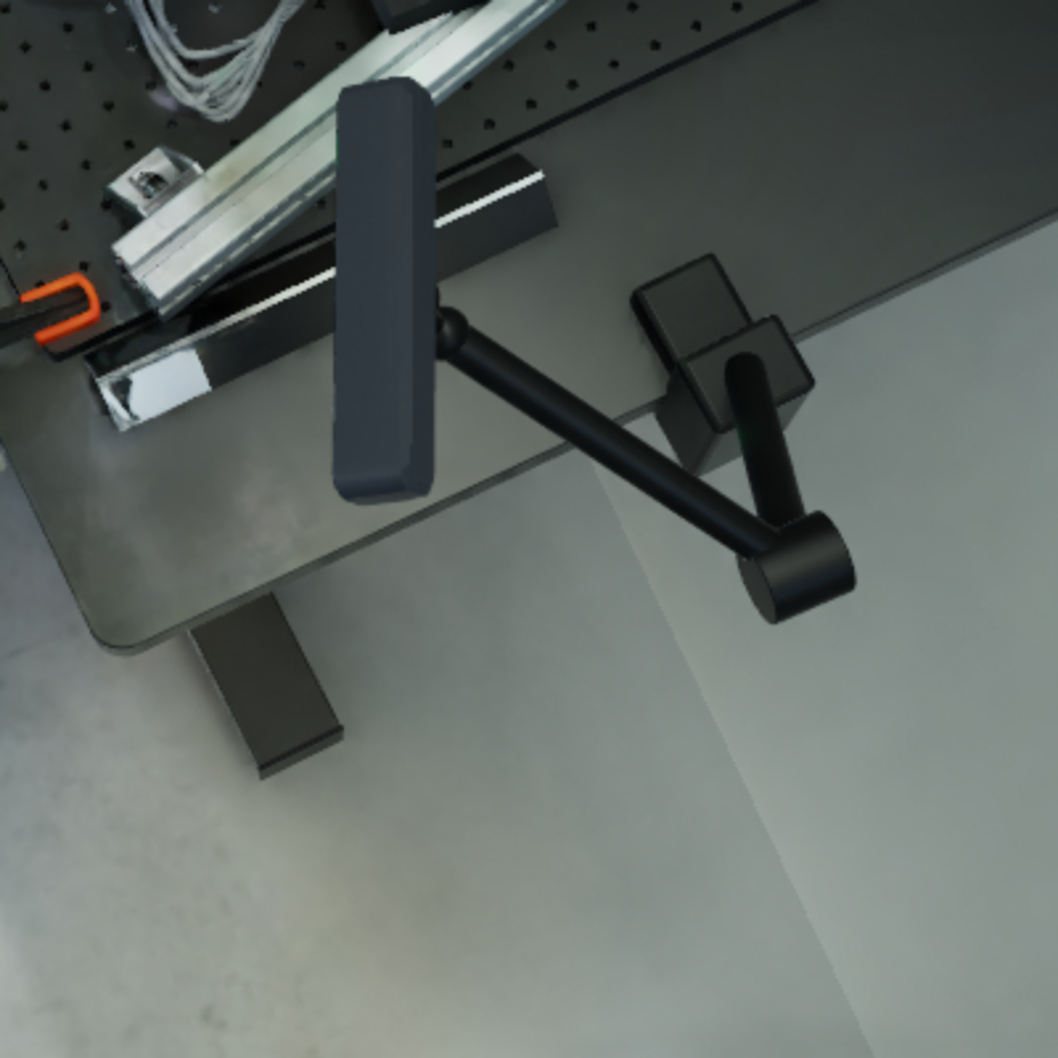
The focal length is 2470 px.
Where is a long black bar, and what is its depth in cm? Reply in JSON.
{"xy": [300, 292], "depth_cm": 129.2}
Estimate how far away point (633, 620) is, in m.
2.00
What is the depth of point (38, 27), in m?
1.34
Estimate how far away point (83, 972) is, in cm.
193.1
